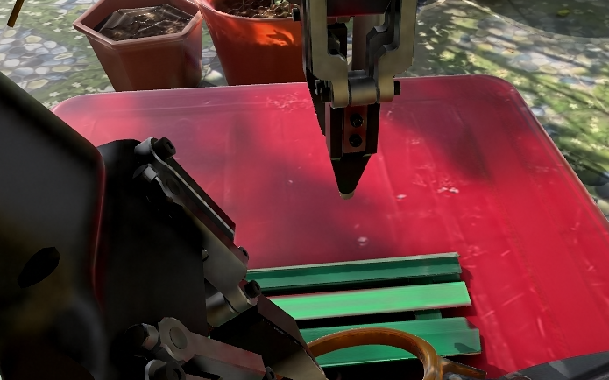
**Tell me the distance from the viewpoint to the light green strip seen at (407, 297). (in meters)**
Roughly 0.334 m.

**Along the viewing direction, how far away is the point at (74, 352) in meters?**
Somewhere near 0.111 m.

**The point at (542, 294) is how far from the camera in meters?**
I'd say 0.337 m.

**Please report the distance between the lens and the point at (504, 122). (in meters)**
Roughly 0.476 m.

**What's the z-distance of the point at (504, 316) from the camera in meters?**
That's 0.326 m.

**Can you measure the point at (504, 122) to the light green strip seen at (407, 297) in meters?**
Straight line: 0.220 m.

